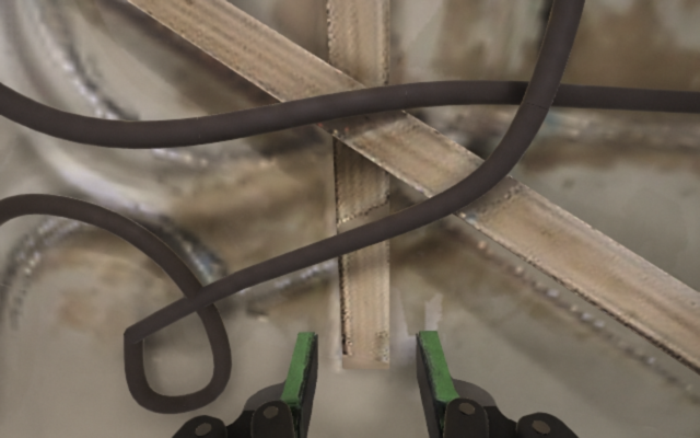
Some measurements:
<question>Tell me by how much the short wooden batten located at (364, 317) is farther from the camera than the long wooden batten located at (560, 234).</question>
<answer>0.047 meters</answer>
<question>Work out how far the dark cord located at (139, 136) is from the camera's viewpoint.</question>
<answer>0.095 meters</answer>
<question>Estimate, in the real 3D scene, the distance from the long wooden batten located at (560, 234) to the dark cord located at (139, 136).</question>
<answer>0.125 meters</answer>
